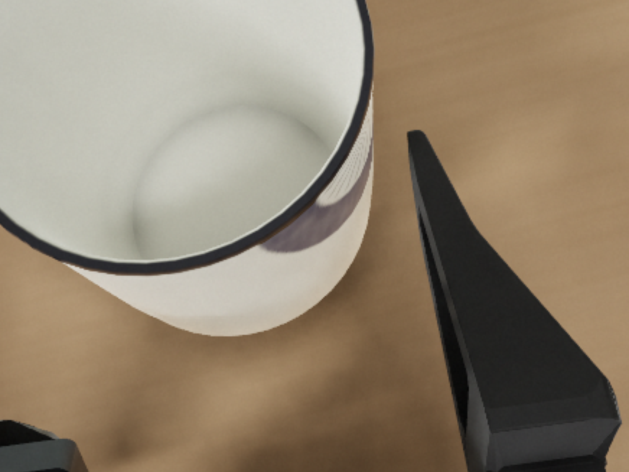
**Between point 476,386 and the white mug located at 243,172, which is nearer the lens?**
point 476,386

**At what distance from the camera does point 508,328 appear in m? Number only.**
0.156

**Can you measure point 217,413 to the white mug located at 243,172 in m? Number only.**
0.064

